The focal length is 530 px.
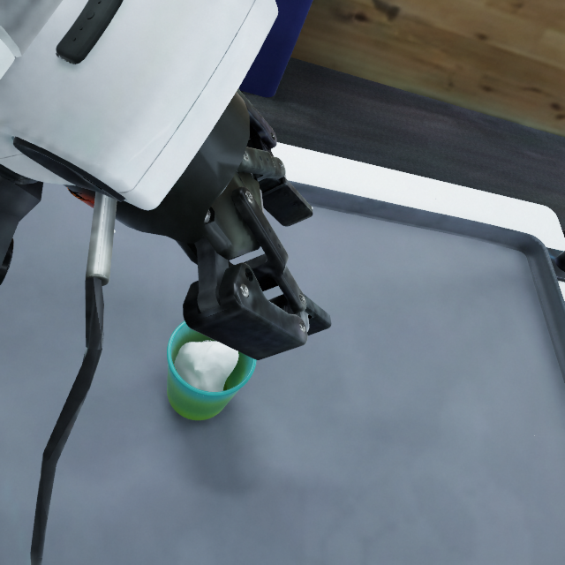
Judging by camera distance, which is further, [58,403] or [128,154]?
[58,403]

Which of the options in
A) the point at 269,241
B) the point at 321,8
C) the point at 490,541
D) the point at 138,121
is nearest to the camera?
the point at 138,121

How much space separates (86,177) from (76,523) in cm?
33.0

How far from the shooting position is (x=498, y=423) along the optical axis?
51.9 cm

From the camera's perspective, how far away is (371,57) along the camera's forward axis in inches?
82.38

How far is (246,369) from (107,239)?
257 mm

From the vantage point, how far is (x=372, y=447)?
46.9 cm

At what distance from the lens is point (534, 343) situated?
58.9 centimetres

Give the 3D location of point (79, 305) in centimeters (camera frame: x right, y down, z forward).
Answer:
(-17.7, 2.0, 46.6)

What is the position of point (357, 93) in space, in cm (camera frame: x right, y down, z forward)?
(29.7, -74.6, 210.0)

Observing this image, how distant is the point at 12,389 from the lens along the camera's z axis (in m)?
0.413

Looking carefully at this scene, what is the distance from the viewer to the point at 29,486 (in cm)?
38.0

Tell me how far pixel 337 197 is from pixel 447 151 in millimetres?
1603

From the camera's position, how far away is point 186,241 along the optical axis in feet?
0.726

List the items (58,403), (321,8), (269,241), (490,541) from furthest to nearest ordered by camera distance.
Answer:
1. (321,8)
2. (490,541)
3. (58,403)
4. (269,241)

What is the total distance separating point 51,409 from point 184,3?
36.7cm

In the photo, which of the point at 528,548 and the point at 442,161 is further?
the point at 442,161

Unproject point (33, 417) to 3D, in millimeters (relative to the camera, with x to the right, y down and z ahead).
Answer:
(-189, 103, 406)

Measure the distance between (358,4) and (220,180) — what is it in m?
1.996

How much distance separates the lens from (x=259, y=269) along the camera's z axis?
251 mm

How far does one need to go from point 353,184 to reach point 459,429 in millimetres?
310

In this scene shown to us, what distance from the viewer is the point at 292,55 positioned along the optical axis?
2.102m

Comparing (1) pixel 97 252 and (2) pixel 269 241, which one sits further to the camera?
(2) pixel 269 241
